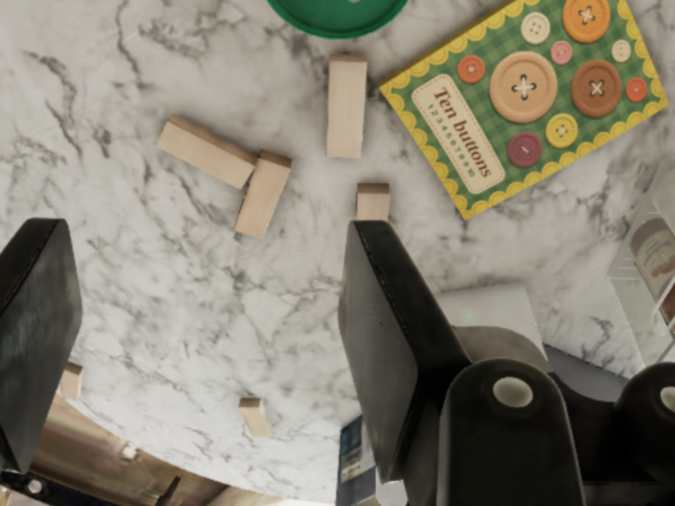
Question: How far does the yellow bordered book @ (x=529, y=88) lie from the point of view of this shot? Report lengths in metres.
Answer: Along the camera's viewing axis, the yellow bordered book @ (x=529, y=88) is 0.346 metres out.

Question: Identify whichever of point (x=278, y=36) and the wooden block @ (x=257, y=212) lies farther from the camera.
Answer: Given point (x=278, y=36) and the wooden block @ (x=257, y=212), the farther one from the lens is the wooden block @ (x=257, y=212).

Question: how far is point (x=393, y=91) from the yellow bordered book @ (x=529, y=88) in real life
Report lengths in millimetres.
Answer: A straight line from the yellow bordered book @ (x=529, y=88) to point (x=393, y=91) would be 100 millimetres long.

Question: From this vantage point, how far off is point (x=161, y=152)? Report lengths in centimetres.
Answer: The range from the camera to point (x=161, y=152) is 39.4 centimetres.

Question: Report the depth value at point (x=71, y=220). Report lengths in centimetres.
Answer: Measured from the camera, point (x=71, y=220) is 44.3 centimetres away.

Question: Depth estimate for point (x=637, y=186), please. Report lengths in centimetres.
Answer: From the lens, point (x=637, y=186) is about 41.4 centimetres away.

